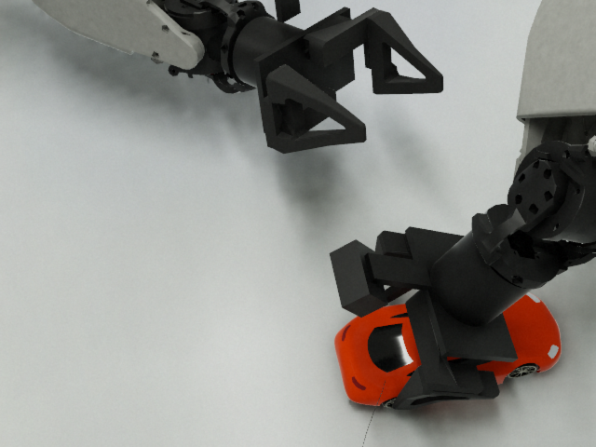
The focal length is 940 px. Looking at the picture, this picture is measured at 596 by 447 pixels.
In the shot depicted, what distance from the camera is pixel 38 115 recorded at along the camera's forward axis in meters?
0.90

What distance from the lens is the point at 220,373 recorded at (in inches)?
29.46

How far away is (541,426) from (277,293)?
0.771 ft

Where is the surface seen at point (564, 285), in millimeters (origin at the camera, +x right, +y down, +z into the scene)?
(220, 51, 773)

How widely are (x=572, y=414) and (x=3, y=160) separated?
55.0 cm

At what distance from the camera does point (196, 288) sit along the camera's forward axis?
0.79 meters

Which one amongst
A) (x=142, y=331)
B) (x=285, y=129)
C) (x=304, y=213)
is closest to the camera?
(x=285, y=129)

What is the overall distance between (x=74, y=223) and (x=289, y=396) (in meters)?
0.25

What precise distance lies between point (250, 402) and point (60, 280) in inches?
7.96

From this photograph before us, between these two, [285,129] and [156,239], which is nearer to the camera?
[285,129]

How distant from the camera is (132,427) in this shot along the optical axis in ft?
2.39

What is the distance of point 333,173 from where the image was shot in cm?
84.6

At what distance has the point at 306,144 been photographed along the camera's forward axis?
27.27 inches

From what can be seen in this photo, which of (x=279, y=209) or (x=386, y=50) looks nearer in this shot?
(x=386, y=50)

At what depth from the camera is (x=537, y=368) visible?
73.6 cm

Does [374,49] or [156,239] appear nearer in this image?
[374,49]

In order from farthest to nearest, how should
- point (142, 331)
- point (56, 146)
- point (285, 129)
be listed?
point (56, 146) > point (142, 331) > point (285, 129)

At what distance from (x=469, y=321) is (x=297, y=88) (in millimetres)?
203

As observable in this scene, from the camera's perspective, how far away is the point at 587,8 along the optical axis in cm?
57.6

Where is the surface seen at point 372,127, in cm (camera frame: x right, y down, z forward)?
(6.9, -9.0, 87.1)

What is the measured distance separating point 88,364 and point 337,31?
0.33 metres

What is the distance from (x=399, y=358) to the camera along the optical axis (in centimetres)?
71.0

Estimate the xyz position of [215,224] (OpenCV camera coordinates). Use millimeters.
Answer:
(-72, 1, 824)
